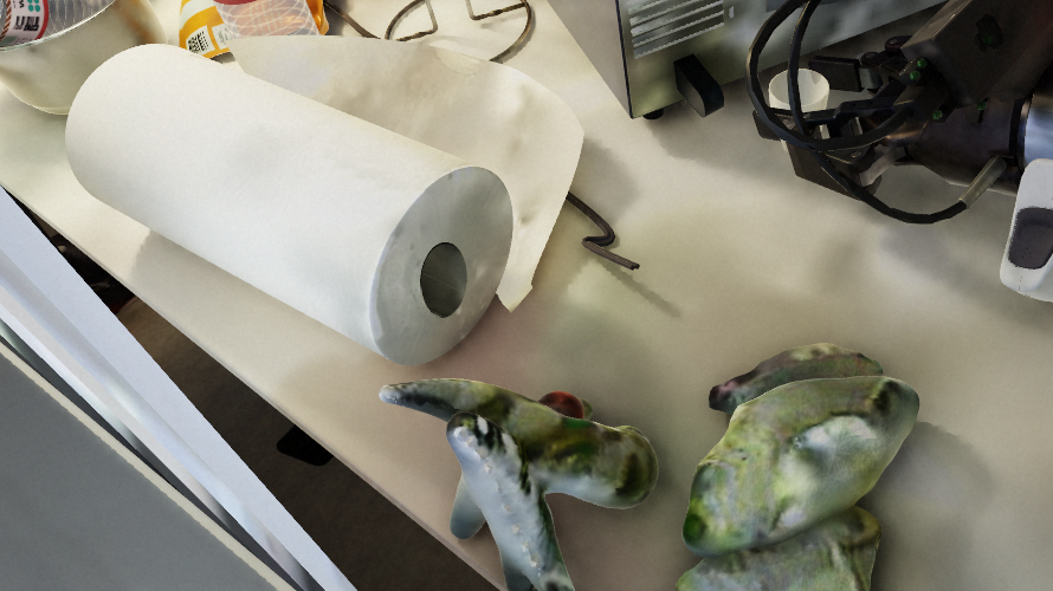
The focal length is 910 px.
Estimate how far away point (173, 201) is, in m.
0.536
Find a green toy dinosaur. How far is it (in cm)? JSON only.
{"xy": [509, 495], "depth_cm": 41.1}
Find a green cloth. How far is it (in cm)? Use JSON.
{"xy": [787, 515], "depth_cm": 41.6}
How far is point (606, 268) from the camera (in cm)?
57.4
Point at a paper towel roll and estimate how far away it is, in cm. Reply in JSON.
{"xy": [316, 151], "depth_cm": 50.1}
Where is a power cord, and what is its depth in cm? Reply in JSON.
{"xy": [590, 244], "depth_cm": 57.7}
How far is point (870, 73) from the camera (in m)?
0.584
